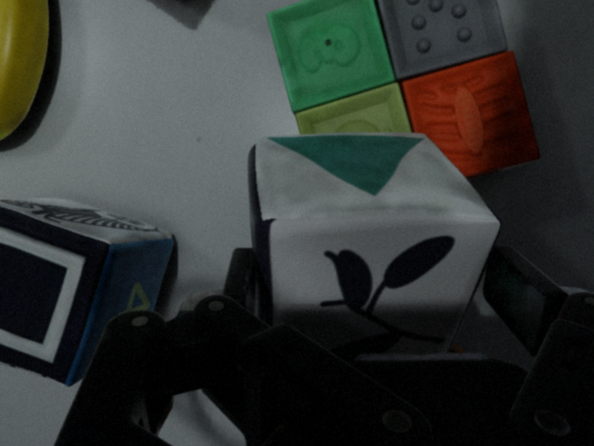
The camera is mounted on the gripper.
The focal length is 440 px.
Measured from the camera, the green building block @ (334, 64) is 0.225 metres away.
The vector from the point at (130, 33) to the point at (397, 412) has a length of 0.299 metres.
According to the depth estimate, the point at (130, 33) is 0.292 metres from the camera.
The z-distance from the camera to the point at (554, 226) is 0.260 metres.
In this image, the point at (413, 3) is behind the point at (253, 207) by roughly 0.070 metres.
